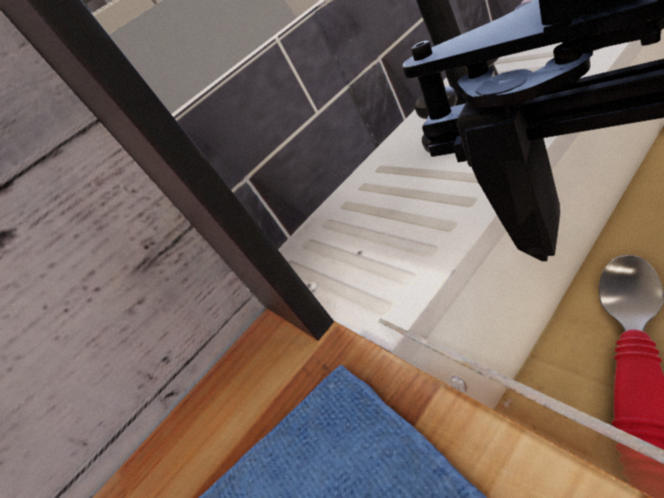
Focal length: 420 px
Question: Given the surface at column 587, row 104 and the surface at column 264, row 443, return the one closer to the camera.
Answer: the surface at column 587, row 104

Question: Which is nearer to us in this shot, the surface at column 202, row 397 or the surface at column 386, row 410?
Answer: the surface at column 386, row 410

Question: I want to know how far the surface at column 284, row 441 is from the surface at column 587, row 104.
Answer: 14.2 cm

